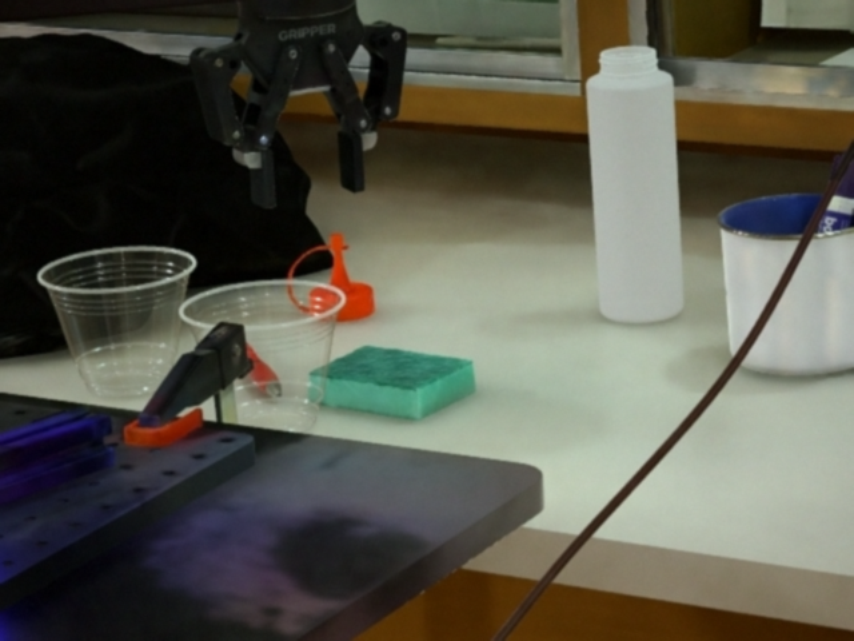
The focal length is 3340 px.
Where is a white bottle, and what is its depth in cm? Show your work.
Position in the image: (623, 154)
Opposite edges: (627, 46), (641, 323)
Apparent size = √((641 - 627)² + (323 - 46)²) = 277 px
Actual size ≈ 17.1 cm
Distance from the camera = focal length · actual size / apparent size = 3340 · 17.1 / 277 = 206.2 cm
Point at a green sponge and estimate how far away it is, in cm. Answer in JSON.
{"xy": [415, 386], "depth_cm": 192.0}
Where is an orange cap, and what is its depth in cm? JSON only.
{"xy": [360, 303], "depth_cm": 212.9}
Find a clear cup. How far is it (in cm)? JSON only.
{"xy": [138, 286], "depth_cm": 196.6}
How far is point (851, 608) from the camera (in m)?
1.65
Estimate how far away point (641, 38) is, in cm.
221.6
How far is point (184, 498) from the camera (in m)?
1.59
